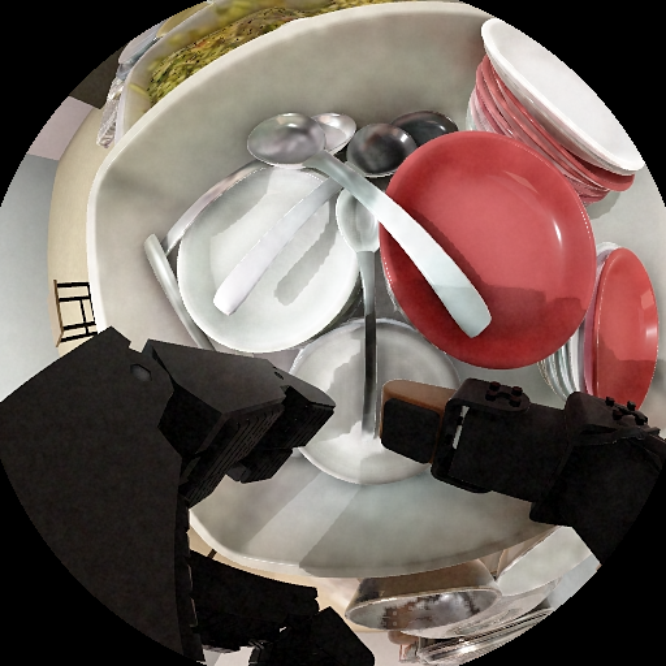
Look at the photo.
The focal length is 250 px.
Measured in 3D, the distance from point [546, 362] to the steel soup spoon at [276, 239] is 14.6 centimeters.
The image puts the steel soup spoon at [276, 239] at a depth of 9.4 centimeters.
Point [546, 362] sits 9.4 centimeters from the camera.
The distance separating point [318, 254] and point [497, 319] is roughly 8.8 centimeters.
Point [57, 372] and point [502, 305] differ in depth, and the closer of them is point [57, 372].
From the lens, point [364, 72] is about 7.1 centimeters away.
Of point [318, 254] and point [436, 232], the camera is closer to point [436, 232].
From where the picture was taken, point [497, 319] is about 8.5 centimeters away.
